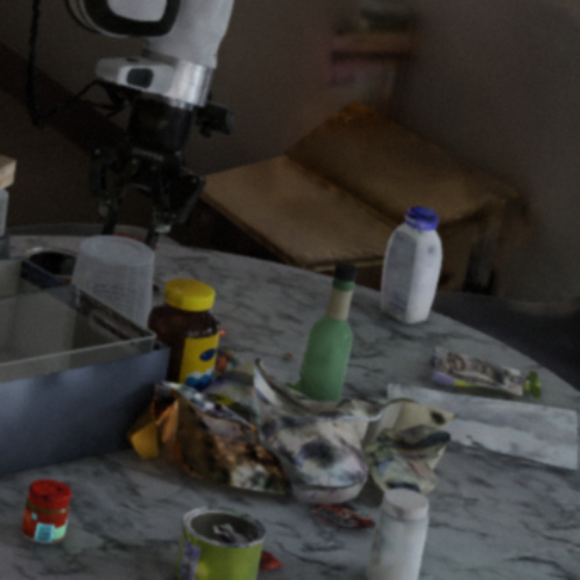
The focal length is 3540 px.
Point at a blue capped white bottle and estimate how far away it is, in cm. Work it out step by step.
Position in the image: (412, 245)
Edges: (401, 320), (419, 229)
Apparent size = √((419 - 401)² + (320 - 229)²) = 93 px
Physical size ≈ 11.6 cm
Depth = focal length · physical size / apparent size = 3540 · 11.6 / 93 = 441.5 cm
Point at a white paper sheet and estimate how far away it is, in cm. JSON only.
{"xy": [519, 429], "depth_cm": 400.8}
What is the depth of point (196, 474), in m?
3.785
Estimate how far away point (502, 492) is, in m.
3.876
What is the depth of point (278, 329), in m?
4.218
